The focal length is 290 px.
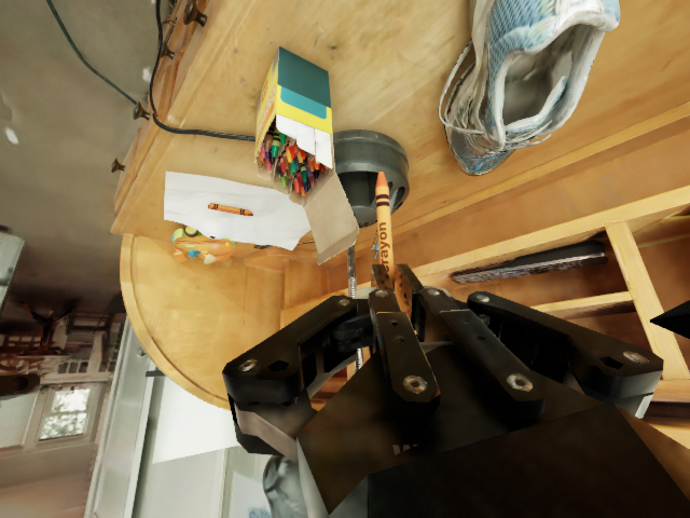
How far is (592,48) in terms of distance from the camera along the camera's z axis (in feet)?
0.698

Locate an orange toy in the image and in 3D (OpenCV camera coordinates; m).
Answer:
(194, 248), at (-0.312, -0.021, 0.609)

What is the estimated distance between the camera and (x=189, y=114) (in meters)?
0.352

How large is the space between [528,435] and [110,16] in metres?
1.344

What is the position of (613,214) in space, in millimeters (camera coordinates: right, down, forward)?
(295, -49, 322)

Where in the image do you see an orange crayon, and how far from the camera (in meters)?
[383,243], 0.174 meters

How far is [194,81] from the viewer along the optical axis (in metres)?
0.317

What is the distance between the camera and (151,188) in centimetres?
48.6

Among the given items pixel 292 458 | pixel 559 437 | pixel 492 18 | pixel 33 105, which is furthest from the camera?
pixel 33 105

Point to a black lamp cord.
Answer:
[248, 137]

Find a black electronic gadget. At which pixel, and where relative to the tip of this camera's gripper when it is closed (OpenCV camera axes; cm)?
(584,258), offset (26.6, -1.3, 18.5)

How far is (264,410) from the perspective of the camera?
0.264 ft

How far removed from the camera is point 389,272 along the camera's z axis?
170 mm

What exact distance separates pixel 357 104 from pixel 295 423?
14.00 inches

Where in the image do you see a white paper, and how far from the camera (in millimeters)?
[179,198], 512 millimeters

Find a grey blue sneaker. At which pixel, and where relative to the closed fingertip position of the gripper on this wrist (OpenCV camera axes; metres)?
(530, 71), offset (0.164, -0.203, 0.126)

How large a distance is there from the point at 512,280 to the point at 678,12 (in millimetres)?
354

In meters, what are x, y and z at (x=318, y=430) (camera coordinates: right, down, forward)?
(-0.006, 0.040, 0.069)

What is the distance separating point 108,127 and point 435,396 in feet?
5.586

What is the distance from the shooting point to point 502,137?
25.5cm

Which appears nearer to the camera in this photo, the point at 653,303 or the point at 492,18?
the point at 492,18

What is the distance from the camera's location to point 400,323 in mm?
97

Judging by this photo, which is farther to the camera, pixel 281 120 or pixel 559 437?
pixel 281 120
